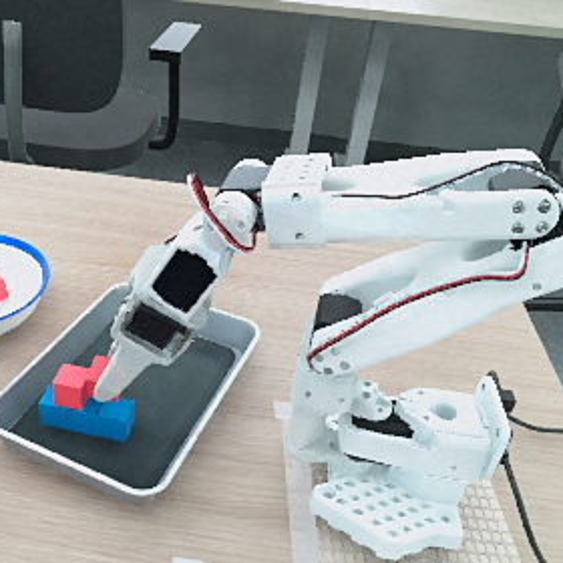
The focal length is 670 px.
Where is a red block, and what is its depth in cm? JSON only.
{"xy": [69, 385], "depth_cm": 44.4}
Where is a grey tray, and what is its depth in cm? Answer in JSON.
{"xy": [19, 401], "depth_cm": 47.4}
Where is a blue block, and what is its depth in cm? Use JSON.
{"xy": [51, 413], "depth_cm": 45.9}
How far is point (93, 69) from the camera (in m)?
1.395
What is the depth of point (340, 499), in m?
0.407
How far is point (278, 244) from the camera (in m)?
0.338
